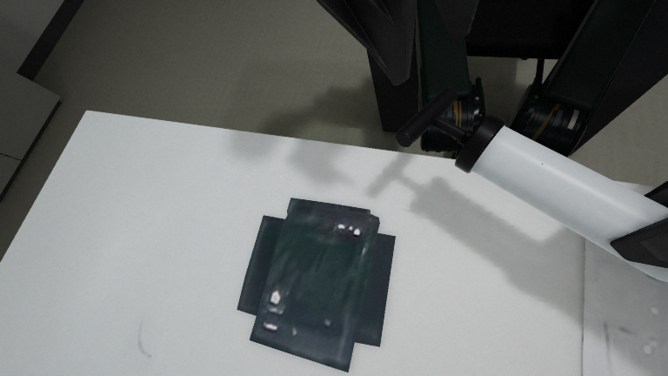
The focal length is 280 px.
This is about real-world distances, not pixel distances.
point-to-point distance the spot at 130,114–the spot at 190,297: 1.733 m
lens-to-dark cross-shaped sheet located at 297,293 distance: 0.282 m
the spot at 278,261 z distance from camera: 0.298 m
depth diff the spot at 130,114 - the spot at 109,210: 1.222 m
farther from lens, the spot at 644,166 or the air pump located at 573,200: The spot at 644,166
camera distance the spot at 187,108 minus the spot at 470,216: 1.238 m
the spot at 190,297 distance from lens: 0.315 m
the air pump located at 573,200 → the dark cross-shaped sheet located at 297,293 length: 0.234 m
